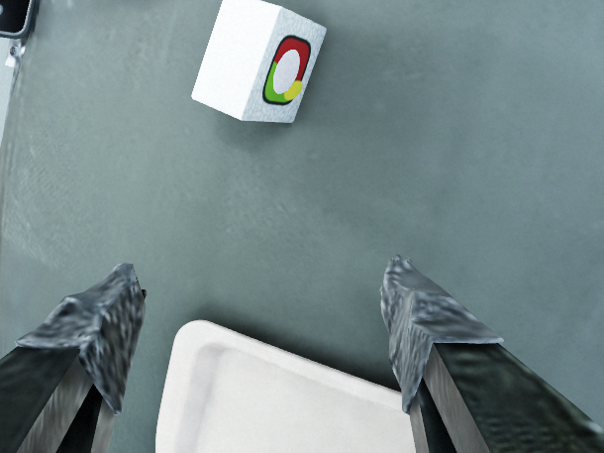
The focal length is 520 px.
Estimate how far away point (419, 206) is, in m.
0.175
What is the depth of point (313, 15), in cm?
18.7
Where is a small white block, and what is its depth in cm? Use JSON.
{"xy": [234, 79], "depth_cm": 16.2}
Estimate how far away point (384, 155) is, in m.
0.179
